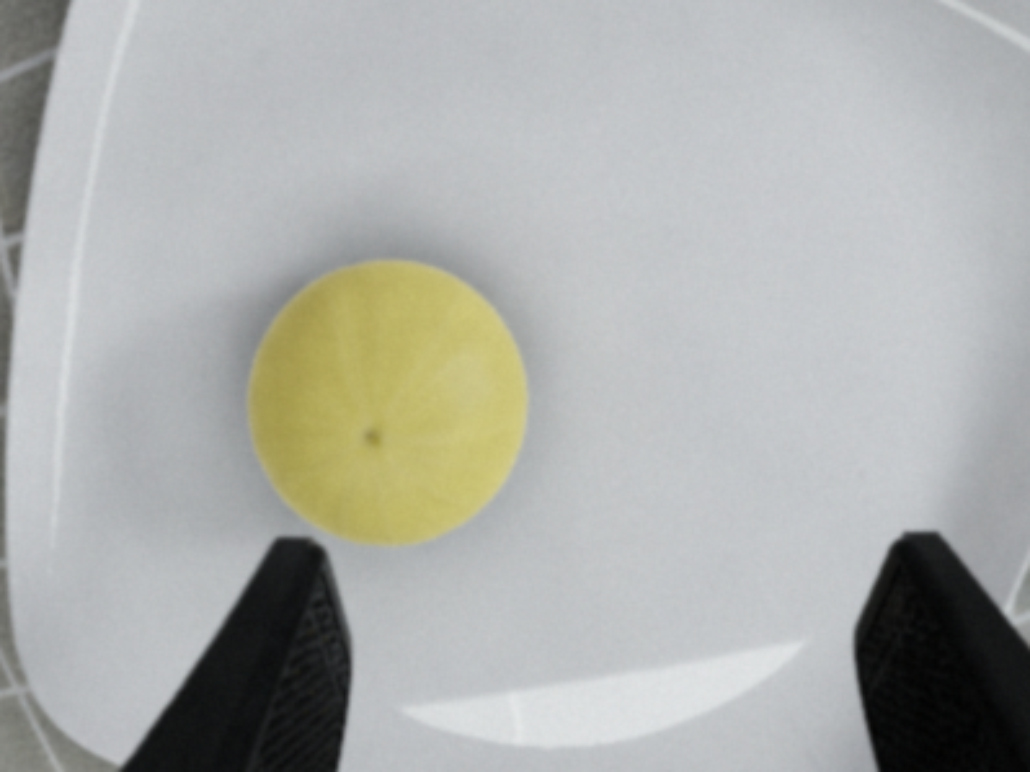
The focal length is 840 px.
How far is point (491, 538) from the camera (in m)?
0.188
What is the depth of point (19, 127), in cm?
16.1
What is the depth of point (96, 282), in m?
0.164
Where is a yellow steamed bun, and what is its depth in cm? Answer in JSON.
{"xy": [365, 367], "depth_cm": 13.8}
